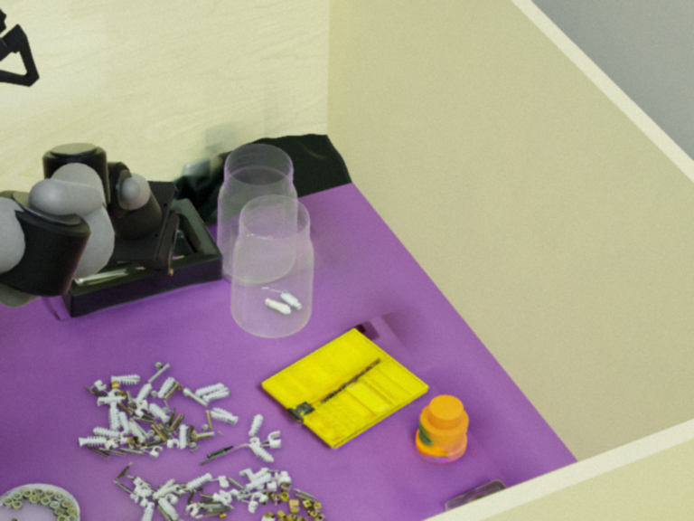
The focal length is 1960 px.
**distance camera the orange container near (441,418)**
6.7 feet

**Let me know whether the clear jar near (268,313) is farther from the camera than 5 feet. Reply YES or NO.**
YES

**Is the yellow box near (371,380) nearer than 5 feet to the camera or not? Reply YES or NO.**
NO

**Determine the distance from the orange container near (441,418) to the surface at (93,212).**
1.6 feet

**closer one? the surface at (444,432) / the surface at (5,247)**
the surface at (5,247)

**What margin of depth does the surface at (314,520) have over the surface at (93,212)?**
0.9 feet

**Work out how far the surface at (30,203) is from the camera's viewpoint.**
5.5 feet

